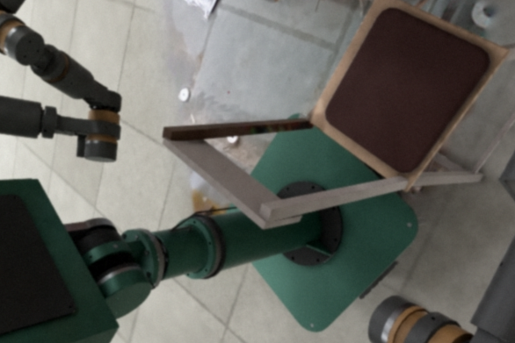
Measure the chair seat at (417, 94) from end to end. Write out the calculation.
Physical size ≈ 23.8 cm
Opposite edges: (357, 51), (453, 119)
Size in pixels = √((453 - 357)² + (119 - 51)²) = 118 px
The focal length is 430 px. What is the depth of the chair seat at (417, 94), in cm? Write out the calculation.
Depth = focal length · physical size / size in pixels = 430 · 23.8 / 118 = 86.7 cm
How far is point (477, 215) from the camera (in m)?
1.20
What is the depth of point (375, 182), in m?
0.80
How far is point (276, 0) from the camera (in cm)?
158.7
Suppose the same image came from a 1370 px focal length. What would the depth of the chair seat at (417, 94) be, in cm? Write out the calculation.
Depth = focal length · physical size / size in pixels = 1370 · 23.8 / 118 = 276.3 cm
